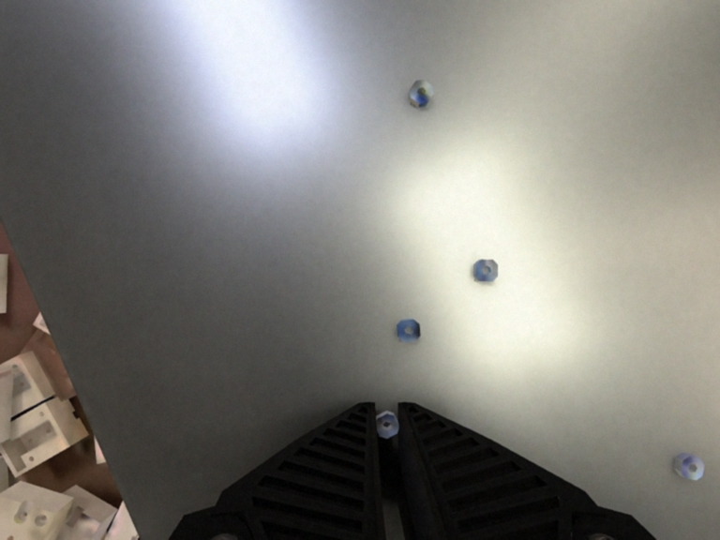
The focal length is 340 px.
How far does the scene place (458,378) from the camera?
0.09 metres

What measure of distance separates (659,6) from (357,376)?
12.8cm

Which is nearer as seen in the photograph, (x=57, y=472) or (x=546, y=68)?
(x=546, y=68)

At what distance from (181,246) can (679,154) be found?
136 mm

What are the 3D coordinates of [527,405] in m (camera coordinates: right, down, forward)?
(0.045, 0.036, 0.092)

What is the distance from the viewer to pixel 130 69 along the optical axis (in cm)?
9.2

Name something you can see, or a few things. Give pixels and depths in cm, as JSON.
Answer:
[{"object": "nut", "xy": [392, 427], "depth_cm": 9.0}]

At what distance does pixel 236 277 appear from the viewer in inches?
3.61

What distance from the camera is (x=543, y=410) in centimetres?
9.2

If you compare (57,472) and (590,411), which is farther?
(57,472)

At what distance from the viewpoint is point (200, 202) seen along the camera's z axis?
9.2 centimetres

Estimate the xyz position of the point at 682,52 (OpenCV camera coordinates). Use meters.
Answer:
(0.087, -0.058, 0.092)

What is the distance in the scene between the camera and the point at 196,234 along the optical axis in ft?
0.30

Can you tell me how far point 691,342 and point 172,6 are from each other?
0.543 feet

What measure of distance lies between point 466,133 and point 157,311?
9.5 cm

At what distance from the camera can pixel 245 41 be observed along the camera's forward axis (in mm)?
92

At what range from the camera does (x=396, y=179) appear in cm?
9.2
